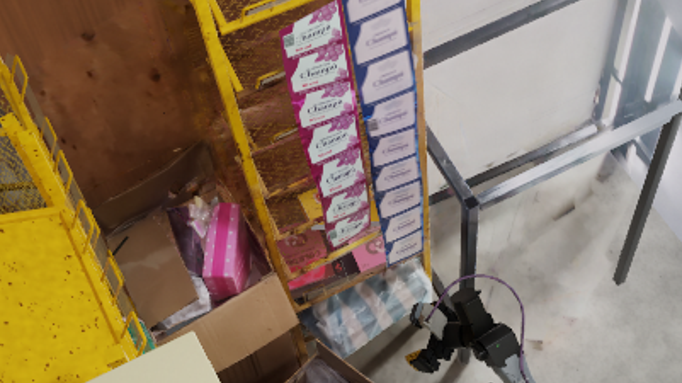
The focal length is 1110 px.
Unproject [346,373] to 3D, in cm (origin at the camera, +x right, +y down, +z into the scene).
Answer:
(1.1, 39.9, 243.4)

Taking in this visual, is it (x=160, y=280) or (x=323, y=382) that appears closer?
(x=160, y=280)

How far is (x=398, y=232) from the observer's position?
7.138ft

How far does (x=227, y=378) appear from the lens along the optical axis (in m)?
2.444

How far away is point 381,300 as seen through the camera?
2462 mm

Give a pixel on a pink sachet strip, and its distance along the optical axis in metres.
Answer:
[332, 130], 1.857 metres

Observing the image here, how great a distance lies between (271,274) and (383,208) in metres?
0.277

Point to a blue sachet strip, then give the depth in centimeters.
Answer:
(366,19), 171.2 centimeters

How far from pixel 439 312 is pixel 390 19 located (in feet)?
2.619

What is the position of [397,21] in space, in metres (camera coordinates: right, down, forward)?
(0.088, -0.265, 1.742)

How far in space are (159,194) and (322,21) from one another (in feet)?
2.483

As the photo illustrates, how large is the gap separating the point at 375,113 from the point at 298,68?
7.88 inches

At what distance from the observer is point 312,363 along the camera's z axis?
2498 mm

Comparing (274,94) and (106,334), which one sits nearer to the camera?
(106,334)

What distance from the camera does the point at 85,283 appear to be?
146.3 centimetres

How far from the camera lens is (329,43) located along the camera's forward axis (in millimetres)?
1691

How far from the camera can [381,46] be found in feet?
5.777

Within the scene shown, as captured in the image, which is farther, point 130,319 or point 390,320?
point 390,320

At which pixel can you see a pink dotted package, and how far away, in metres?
(232, 280), 2.132 metres

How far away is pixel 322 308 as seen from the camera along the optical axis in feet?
8.047
